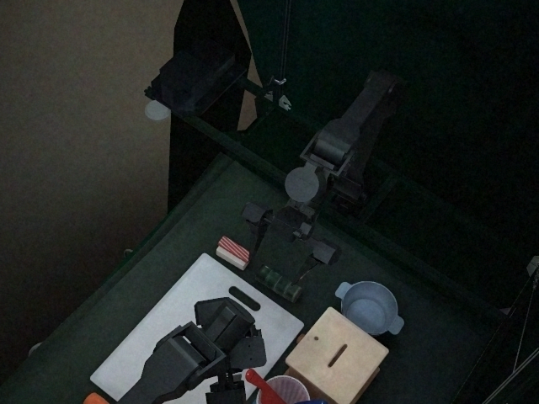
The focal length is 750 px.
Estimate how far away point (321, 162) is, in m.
1.275
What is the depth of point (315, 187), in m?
1.220
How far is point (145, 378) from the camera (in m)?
1.043
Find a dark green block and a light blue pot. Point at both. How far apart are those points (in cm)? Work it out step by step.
Dark green block: at (274, 282), depth ≈ 162.4 cm
Light blue pot: at (361, 297), depth ≈ 163.9 cm
Gap in the image plane ≈ 19.2 cm
Depth gap = 163.9 - 162.4 = 1.5 cm
Straight-line distance = √(gap in the image plane² + depth gap²) = √(19.2² + 1.5²) = 19.3 cm
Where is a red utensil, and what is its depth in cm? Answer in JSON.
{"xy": [254, 377], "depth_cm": 138.5}
